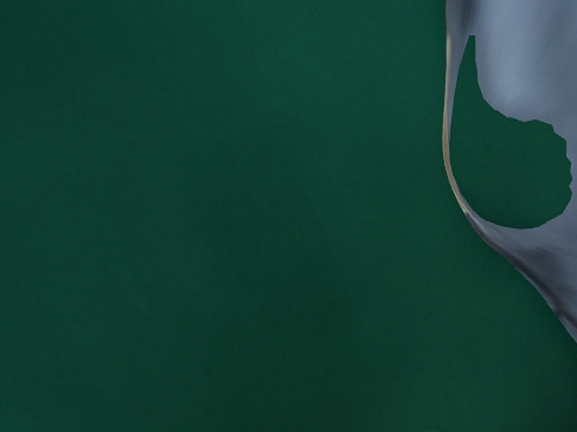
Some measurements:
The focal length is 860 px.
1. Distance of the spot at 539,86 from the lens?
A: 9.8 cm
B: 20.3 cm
B
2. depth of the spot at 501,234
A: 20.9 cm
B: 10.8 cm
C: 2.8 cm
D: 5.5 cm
A
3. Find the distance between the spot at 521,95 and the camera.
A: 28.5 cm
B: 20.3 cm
B
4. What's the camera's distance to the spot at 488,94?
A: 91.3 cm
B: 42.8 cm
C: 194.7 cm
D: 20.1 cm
D
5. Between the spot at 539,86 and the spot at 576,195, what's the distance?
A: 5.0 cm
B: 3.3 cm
B
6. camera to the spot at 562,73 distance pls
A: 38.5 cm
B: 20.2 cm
B
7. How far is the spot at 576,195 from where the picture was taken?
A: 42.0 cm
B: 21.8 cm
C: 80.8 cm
B
